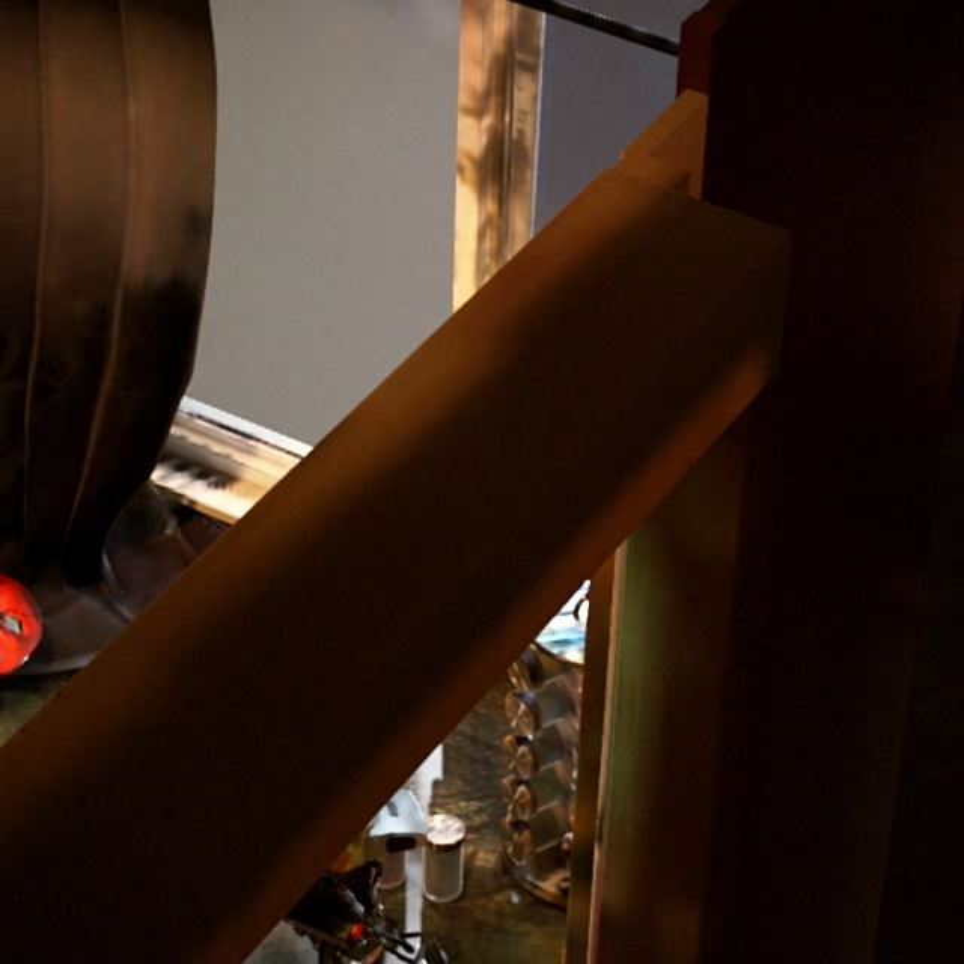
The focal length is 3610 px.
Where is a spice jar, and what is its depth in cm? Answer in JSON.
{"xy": [446, 875], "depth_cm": 367.5}
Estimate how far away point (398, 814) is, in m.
3.475
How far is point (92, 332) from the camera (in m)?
3.924
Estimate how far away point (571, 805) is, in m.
3.647
